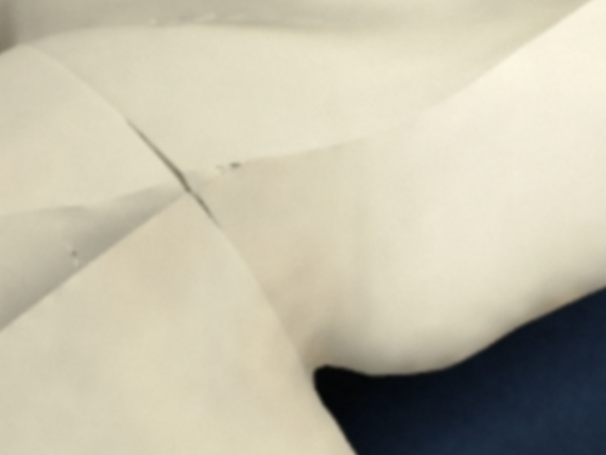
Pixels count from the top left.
**Question:** Distance of the white cloth at (252,36) from the lens?
A) 15.7 cm B) 7.9 cm
**Answer:** A

**Question:** Can you tell how far the spot at (181,136) is from the camera?
A) 7.4 cm B) 24.1 cm C) 4.1 cm D) 13.3 cm
**Answer:** D

**Question:** Find the distance between the spot at (548,27) and the camera.
A) 4.1 cm B) 15.0 cm C) 2.2 cm D) 7.9 cm
**Answer:** B

**Question:** distance the spot at (548,27) and the white cloth at (252,36)
A) 3.2 cm B) 2.1 cm
**Answer:** A

